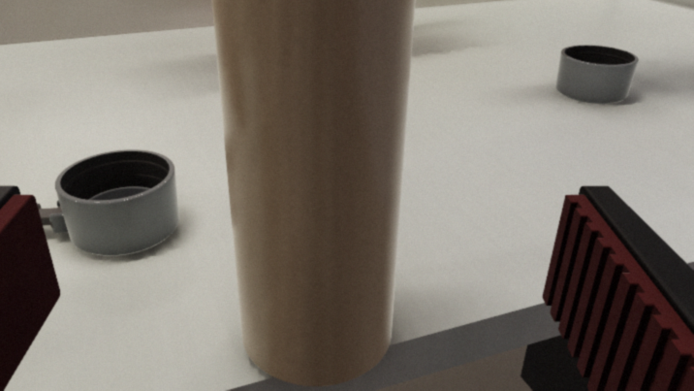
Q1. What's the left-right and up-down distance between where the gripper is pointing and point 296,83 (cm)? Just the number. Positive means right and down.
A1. [-0.3, -0.8]

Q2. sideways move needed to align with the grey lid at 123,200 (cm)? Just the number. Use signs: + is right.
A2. -8.3

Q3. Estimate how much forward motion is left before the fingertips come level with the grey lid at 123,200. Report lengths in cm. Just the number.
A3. 12.4

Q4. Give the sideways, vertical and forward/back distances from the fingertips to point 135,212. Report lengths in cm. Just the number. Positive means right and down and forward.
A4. [-7.9, 7.9, 12.6]

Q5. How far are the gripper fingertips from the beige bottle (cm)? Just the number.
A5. 5.2

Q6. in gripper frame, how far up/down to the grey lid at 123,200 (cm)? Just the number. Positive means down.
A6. 7.2

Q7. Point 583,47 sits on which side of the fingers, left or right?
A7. right

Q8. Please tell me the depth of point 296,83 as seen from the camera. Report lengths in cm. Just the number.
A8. 15.0

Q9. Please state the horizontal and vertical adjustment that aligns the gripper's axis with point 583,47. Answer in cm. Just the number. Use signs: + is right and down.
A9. [21.0, 7.2]

